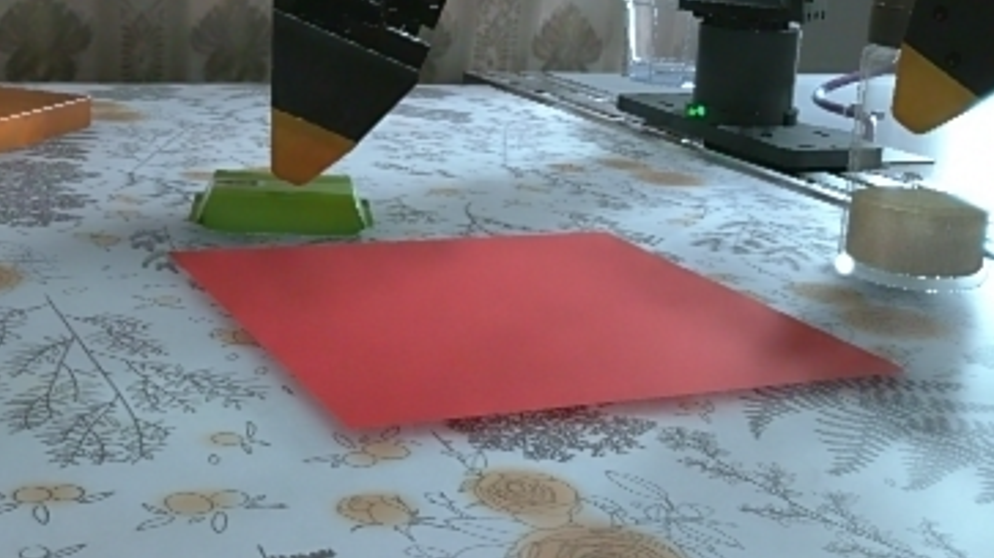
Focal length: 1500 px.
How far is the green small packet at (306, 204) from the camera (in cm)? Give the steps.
Real size ≈ 7.7 cm
Edges: (194, 199), (369, 208)
Size in the image = √((369 − 194)² + (208 − 199)²) = 175 px
Distance = focal length × real size / size in the image = 1500 × 7.7 / 175 = 66.0 cm
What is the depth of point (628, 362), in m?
0.479
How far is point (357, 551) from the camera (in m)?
0.341
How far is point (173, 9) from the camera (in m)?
1.102
